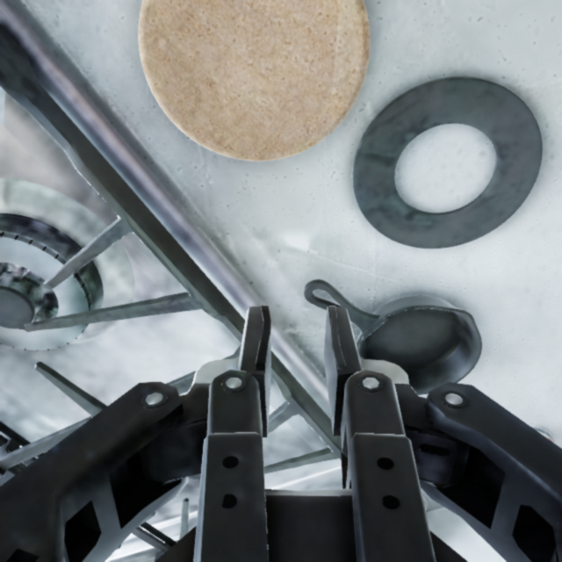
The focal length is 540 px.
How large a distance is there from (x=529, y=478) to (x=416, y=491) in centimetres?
2.7

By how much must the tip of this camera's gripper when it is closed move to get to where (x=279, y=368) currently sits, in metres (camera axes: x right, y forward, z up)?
(-0.006, 0.230, -0.049)

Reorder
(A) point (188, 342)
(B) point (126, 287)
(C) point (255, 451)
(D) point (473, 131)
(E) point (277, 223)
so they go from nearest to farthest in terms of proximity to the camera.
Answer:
(C) point (255, 451) < (D) point (473, 131) < (E) point (277, 223) < (B) point (126, 287) < (A) point (188, 342)

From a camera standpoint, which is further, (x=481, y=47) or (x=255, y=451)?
(x=481, y=47)

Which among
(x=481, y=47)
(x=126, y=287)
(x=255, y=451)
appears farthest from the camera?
(x=126, y=287)

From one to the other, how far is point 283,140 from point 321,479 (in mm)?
407

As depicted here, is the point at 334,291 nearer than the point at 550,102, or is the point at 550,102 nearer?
the point at 550,102

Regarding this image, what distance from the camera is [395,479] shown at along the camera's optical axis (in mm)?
98

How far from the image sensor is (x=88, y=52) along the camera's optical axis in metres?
0.30

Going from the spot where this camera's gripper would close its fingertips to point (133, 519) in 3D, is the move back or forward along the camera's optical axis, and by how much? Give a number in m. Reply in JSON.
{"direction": "back", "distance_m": 0.053}

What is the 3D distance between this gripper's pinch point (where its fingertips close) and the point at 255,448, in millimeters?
73

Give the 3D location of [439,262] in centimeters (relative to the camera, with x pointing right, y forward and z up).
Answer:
(11.2, 38.1, 1.3)

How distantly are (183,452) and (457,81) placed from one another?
0.852 feet

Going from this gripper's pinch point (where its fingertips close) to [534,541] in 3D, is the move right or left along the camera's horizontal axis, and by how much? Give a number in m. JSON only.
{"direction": "right", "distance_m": 0.048}

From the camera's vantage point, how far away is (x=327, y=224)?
36.4 centimetres

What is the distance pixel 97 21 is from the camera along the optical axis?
0.955 feet

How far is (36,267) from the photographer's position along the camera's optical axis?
38.8cm

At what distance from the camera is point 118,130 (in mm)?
328

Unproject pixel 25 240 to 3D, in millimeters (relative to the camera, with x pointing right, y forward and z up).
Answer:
(-179, 376, 29)

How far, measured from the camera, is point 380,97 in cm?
31.1

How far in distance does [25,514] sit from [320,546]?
0.05 meters

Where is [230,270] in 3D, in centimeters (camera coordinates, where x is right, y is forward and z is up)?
(-3.6, 38.7, 0.7)

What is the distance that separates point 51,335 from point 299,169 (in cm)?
24.2

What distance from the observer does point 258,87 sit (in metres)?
0.28

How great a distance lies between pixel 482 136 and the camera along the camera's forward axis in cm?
32.3

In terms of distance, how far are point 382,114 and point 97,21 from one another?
0.17 m
